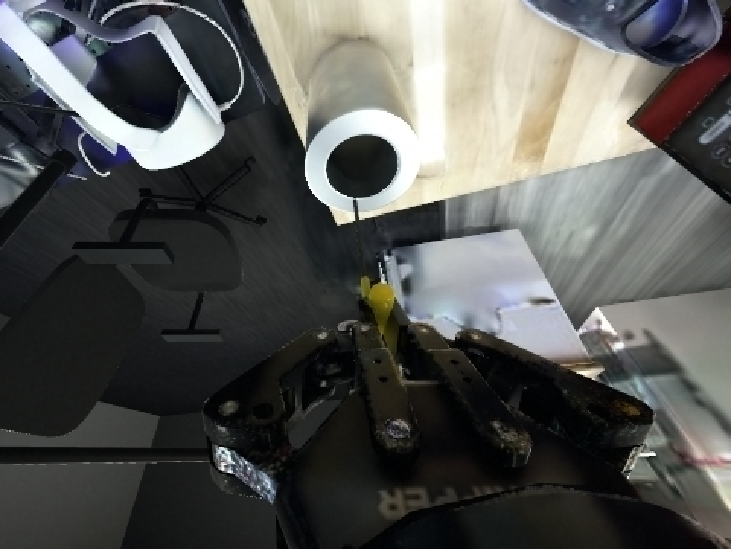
Is the camera more than 54 cm away from the silver metal cylinder located at [376, 170]? no
Measure how far the silver metal cylinder located at [376, 170] and the point at [213, 238] are from each other. My estimate is 95.3 cm.
Based on this photo, what's the distance between the point at [180, 267] and the yellow hex key located at [386, 292]? It comes to 129.6 cm.
How far are the point at [497, 519] and the point at [369, 23] from each other? Roughly 38.4 cm.
Guess how far the yellow hex key located at [386, 292] is from the lens. Depth: 14.9 cm.
How far from the point at [577, 58] is the point at [477, 427]? I get 44.1 cm.
Distance of the point at [213, 238] from the lens? 104.3 cm, roughly.
From this vantage point, how far off is the point at [9, 420]? Looks like 67.4 cm.
